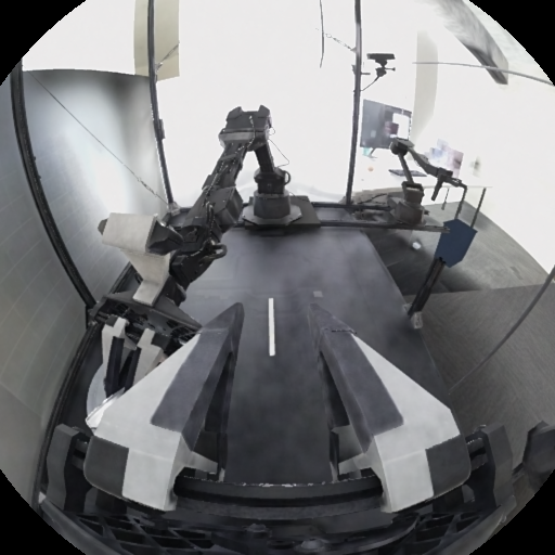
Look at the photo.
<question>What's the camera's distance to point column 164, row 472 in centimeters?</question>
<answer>3.4 centimeters or so.</answer>
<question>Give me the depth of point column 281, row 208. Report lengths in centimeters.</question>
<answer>It's about 72.6 centimeters away.</answer>
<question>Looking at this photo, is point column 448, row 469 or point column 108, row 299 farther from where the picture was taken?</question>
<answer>Point column 108, row 299, by depth.</answer>
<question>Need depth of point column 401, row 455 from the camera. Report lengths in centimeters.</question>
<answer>Estimated at 3.7 centimeters.</answer>
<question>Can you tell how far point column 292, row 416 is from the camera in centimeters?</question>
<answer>Roughly 31.8 centimeters.</answer>
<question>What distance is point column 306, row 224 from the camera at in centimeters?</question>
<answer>Depth: 73.8 centimeters.</answer>
